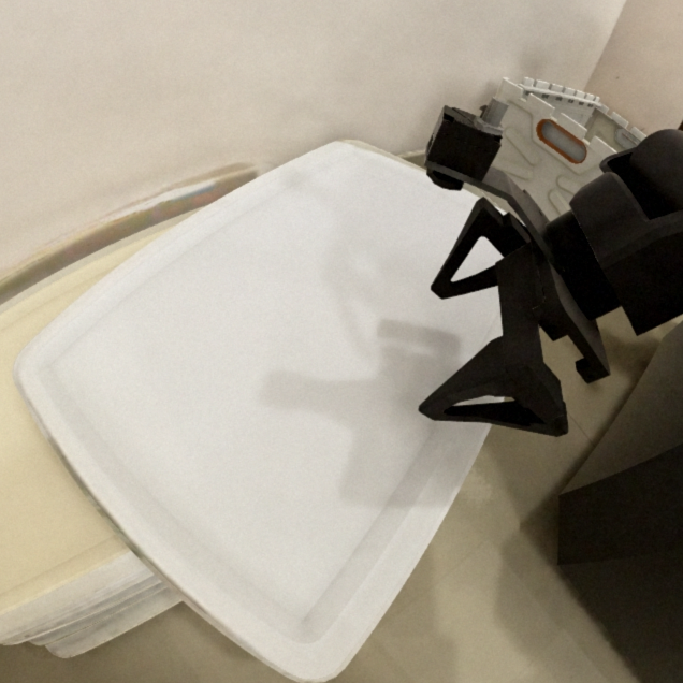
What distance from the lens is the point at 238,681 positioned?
255 millimetres

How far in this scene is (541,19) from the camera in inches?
17.89

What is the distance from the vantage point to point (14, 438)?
236 millimetres

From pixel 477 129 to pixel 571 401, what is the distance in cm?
51.6

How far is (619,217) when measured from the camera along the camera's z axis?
11.4cm

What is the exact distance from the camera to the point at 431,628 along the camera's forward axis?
1.008 feet

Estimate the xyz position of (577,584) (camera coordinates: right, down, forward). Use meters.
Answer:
(0.266, 0.282, 0.289)

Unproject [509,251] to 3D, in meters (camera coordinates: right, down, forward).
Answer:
(0.113, -0.061, 0.223)

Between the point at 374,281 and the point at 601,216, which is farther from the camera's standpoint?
the point at 374,281

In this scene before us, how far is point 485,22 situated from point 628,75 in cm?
61.3

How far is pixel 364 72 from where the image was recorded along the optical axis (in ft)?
1.402

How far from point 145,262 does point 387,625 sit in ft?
1.462

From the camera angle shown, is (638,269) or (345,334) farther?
(345,334)

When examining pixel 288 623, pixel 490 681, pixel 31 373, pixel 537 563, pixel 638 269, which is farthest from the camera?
pixel 537 563

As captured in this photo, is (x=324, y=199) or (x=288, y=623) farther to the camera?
(x=324, y=199)

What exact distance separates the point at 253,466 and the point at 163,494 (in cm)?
6.5

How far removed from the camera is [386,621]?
0.311 m

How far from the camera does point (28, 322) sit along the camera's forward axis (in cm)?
30.4

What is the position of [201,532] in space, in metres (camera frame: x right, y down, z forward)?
(-0.090, 0.119, 0.197)

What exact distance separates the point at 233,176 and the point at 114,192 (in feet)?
0.551

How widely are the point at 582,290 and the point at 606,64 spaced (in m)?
1.128

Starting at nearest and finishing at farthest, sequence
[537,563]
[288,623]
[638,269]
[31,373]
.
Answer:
[638,269]
[288,623]
[31,373]
[537,563]

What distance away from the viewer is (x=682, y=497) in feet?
0.594
